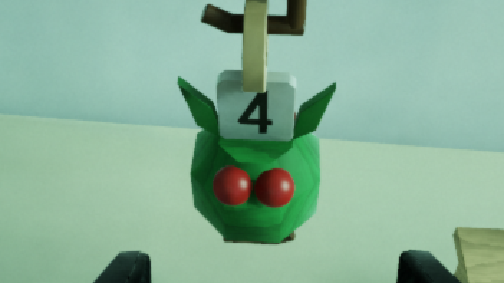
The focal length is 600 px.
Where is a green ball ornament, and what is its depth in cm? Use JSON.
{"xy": [241, 155], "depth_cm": 15.9}
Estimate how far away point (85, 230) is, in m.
0.377
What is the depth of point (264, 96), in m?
0.152
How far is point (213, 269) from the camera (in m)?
0.357
